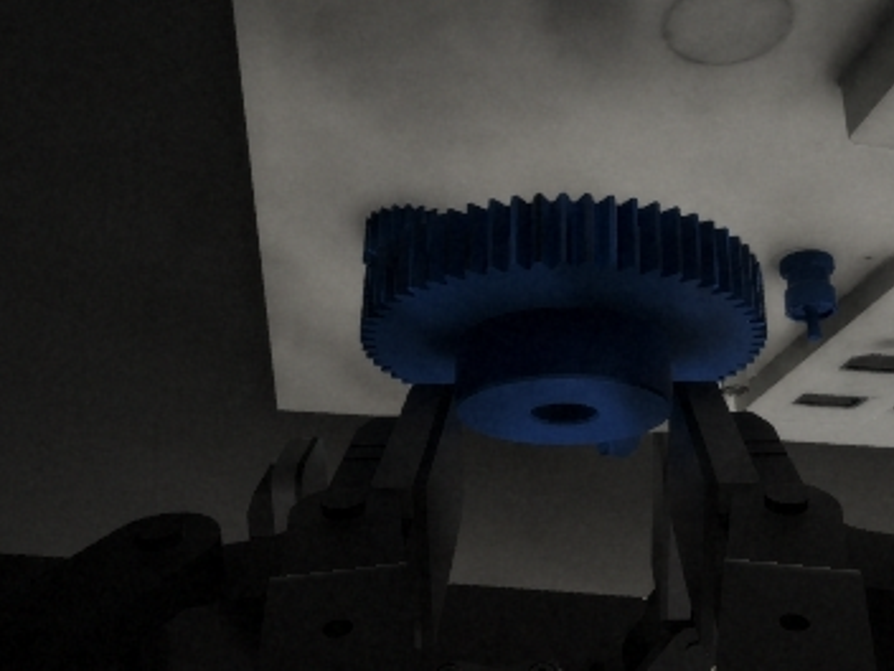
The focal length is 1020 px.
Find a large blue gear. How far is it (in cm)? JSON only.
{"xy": [481, 293], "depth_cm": 13.8}
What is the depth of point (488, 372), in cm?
14.2
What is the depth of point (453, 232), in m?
0.14
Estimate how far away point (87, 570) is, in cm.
10.0
